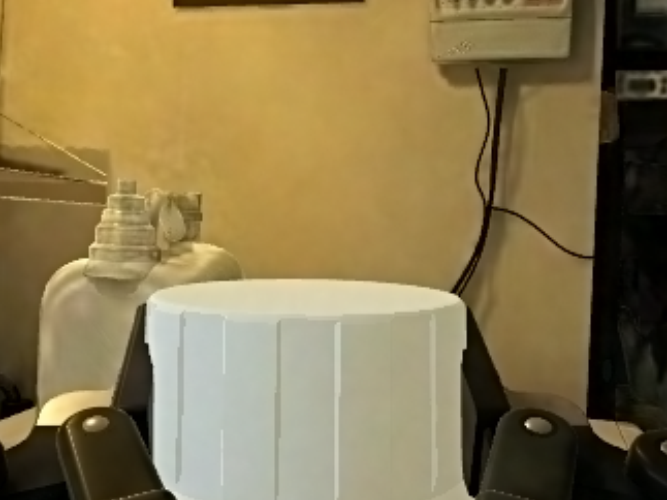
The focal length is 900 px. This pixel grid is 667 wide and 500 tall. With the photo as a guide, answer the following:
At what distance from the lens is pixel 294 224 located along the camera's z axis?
1292 millimetres

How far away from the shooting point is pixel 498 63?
1.228 m

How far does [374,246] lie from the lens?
127.3 centimetres

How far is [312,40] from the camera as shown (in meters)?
1.281

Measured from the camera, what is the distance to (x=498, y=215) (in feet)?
4.076

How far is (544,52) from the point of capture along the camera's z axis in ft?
3.929

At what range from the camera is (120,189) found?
0.813m

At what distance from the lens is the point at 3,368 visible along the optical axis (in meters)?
1.378

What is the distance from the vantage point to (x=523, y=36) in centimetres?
120.1
